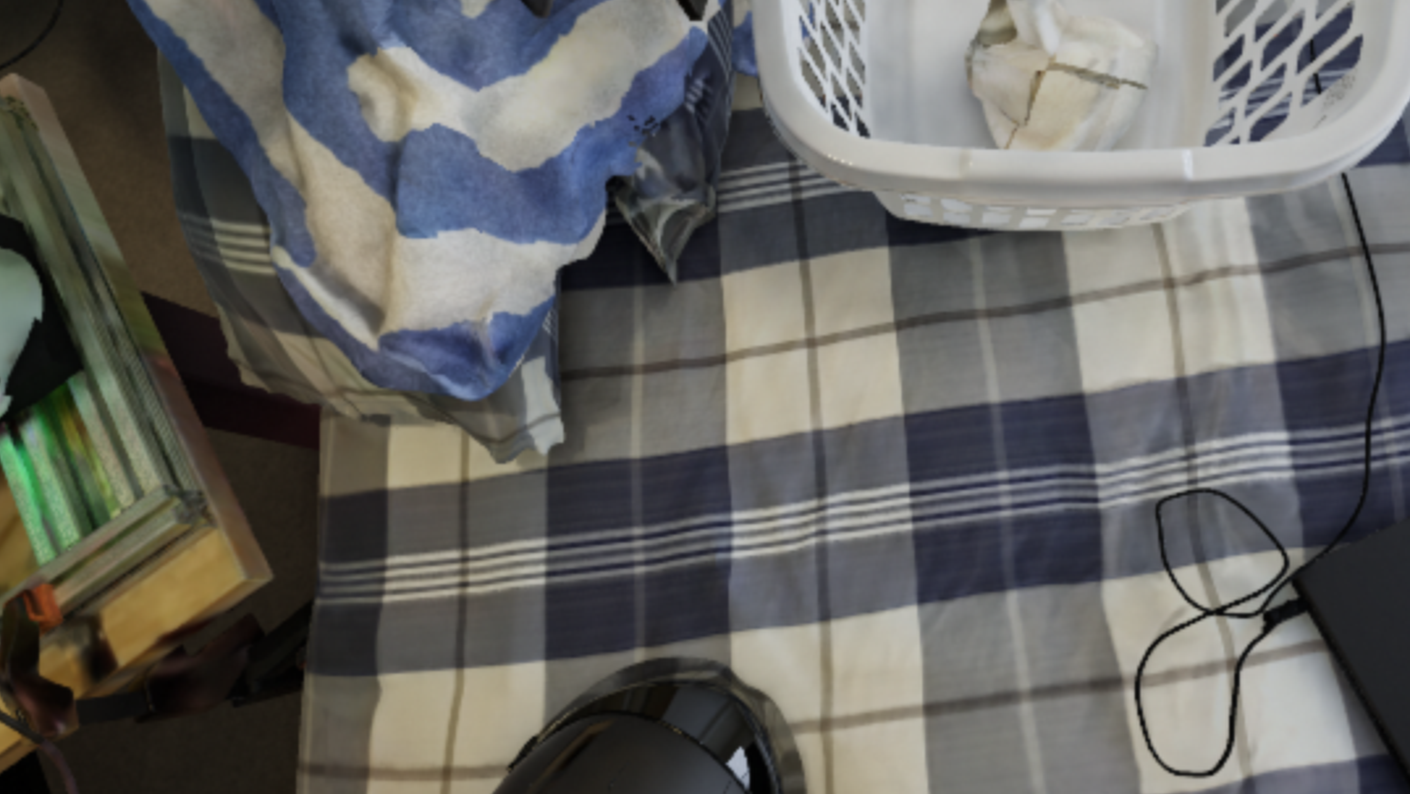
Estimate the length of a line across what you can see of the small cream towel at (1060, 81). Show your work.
Actual span: about 15.1 cm
Endpoints: (975, 37), (1134, 120)
Span in the image = sqrt((1134 - 975)^2 + (120 - 37)^2) = 179 px
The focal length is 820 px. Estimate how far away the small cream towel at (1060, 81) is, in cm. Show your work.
Depth = focal length * actual span / span in the image = 820 * 15.1 / 179 = 69.2 cm
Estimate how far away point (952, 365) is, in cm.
72.2
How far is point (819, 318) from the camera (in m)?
0.743
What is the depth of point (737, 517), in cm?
71.3
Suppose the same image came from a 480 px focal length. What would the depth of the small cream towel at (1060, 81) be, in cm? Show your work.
Depth = focal length * actual span / span in the image = 480 * 15.1 / 179 = 40.5 cm
